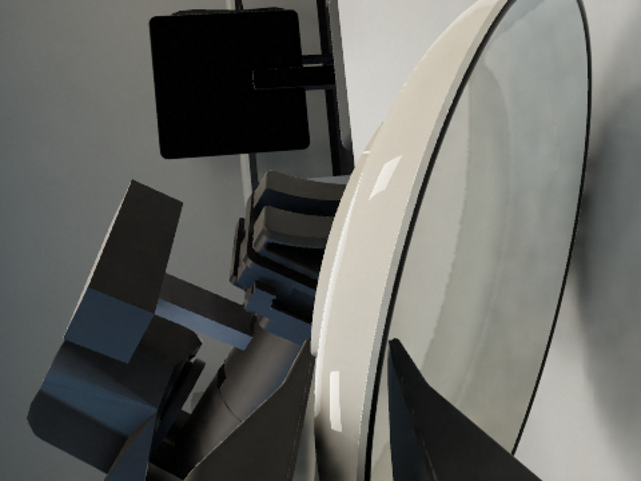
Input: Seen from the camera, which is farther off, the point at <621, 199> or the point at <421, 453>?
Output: the point at <621, 199>
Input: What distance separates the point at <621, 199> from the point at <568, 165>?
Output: 2.7 centimeters
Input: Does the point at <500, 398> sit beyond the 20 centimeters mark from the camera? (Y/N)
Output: Y
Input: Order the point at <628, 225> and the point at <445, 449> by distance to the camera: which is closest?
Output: the point at <445, 449>
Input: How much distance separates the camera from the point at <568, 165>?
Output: 29.3 centimeters
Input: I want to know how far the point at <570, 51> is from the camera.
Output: 25.5 centimeters
